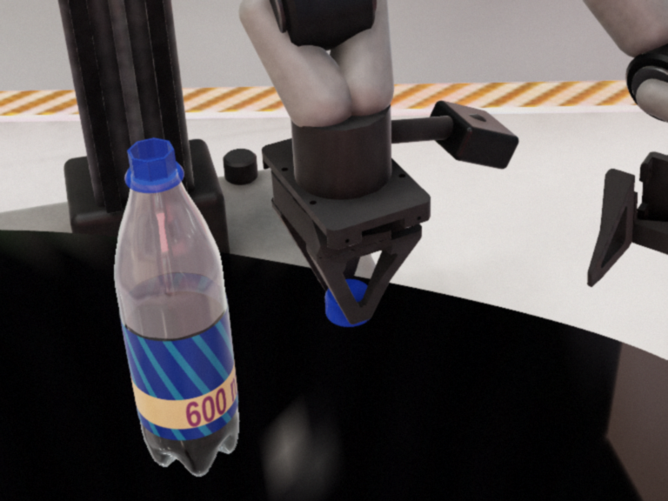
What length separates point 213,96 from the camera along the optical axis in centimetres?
191.9

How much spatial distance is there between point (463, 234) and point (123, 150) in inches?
23.66

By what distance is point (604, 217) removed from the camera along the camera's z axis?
763 mm

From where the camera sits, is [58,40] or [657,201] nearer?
[657,201]

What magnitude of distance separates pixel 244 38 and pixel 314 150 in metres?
1.515

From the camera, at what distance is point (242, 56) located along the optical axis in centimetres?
203.9

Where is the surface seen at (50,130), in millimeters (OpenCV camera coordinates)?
(-461, -195, 1845)

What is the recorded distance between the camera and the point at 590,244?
155.1 centimetres

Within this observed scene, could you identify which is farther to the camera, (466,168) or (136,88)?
(466,168)

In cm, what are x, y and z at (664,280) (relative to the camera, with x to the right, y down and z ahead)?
(43.3, 3.9, 148.3)

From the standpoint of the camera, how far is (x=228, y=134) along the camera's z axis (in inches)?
71.61

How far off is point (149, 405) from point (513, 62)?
1437 millimetres

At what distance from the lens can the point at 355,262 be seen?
0.726 metres

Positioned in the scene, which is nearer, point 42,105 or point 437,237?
point 437,237

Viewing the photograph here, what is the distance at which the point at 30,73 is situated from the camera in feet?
6.594

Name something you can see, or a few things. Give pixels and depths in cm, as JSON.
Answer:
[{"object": "cola bottle", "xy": [194, 320], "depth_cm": 64.3}]

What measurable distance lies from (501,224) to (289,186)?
38.30 inches

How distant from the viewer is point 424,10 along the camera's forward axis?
2.172m
